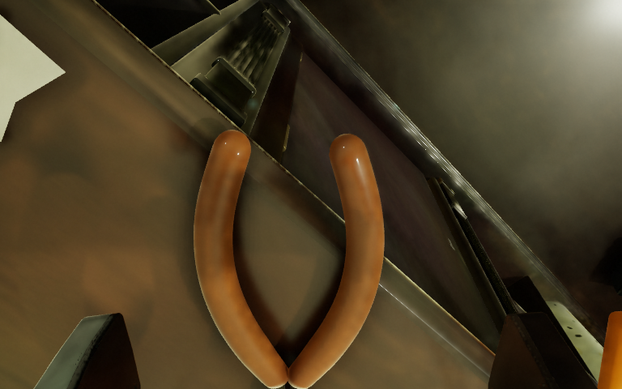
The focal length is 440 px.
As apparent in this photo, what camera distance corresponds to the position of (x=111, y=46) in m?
0.100

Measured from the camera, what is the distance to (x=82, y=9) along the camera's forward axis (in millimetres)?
98

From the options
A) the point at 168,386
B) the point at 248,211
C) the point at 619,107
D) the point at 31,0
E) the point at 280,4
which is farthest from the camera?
the point at 619,107

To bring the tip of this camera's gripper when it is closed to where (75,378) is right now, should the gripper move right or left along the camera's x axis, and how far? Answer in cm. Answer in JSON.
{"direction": "left", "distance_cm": 3.6}

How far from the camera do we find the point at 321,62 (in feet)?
1.129

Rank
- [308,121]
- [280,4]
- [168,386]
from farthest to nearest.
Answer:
[280,4] > [308,121] > [168,386]

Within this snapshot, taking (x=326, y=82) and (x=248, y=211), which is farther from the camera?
(x=326, y=82)

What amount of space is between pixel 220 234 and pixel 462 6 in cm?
29.7

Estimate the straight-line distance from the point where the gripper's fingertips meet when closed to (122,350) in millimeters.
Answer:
37

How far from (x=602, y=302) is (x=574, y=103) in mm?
232

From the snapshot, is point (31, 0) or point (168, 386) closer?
point (31, 0)

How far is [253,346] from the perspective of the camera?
0.424 feet

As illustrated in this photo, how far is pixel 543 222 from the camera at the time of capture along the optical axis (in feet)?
1.367

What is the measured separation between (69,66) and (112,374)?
6.9 centimetres

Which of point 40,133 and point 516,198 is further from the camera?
point 516,198

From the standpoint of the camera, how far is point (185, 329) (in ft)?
0.460

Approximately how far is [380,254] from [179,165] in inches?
2.22

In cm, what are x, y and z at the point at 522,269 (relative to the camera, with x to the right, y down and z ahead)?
(21.0, 7.4, 43.6)

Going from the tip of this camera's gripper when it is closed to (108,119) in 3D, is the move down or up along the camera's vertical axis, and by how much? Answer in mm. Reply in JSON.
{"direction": "up", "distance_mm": 46}

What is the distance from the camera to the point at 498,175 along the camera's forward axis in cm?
39.4

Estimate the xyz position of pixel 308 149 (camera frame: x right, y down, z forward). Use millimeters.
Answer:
(-1, -19, 189)

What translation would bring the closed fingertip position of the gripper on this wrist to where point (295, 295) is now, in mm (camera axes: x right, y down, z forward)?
(-5, 3, 41)

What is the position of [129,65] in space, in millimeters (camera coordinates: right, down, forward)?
(-42, -30, 101)

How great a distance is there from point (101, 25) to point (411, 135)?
0.303m

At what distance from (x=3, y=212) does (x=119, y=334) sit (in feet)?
0.220

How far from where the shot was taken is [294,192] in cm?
11.9

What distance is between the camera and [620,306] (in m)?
0.464
